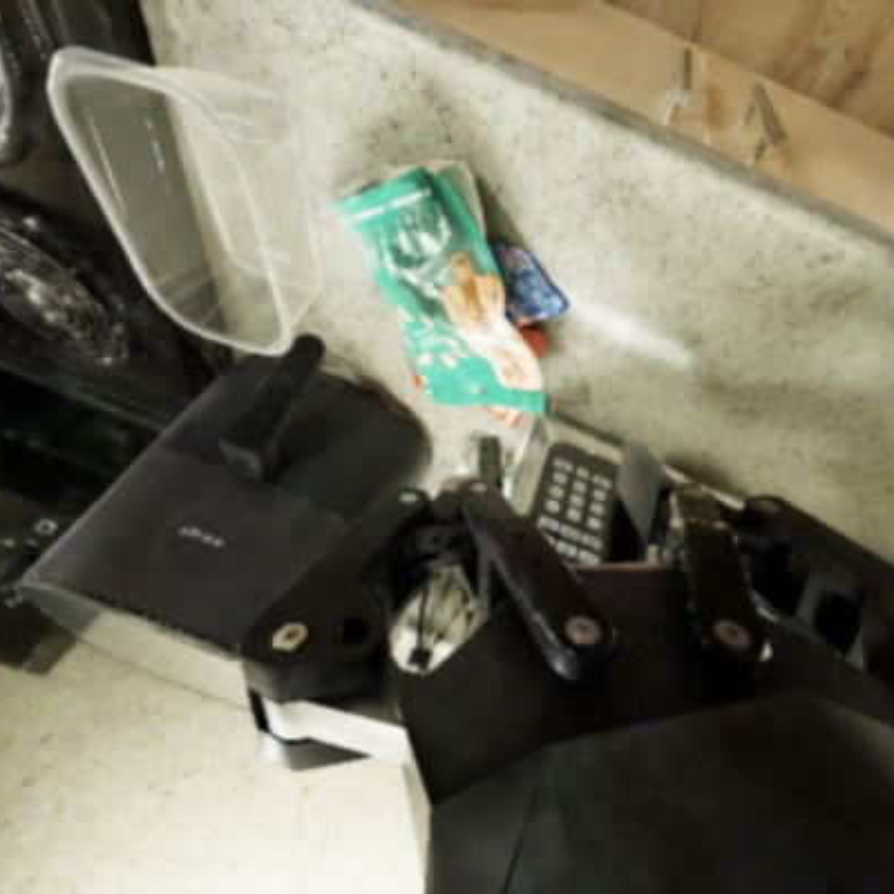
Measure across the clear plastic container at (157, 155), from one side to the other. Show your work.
Real span ≈ 15.4 cm
Edge pixels: (114, 232), (297, 135)
Apparent span = √((297 − 114)² + (232 − 135)²) = 207 px
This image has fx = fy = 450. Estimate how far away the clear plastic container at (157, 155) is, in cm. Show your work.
Depth = focal length × real span ÷ apparent span = 450 × 15.4 ÷ 207 = 33.5 cm
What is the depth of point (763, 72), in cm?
85.9
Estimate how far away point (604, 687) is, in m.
0.072
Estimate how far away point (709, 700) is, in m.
0.070
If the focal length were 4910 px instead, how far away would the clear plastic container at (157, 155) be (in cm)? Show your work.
Depth = focal length × real span ÷ apparent span = 4910 × 15.4 ÷ 207 = 365.3 cm
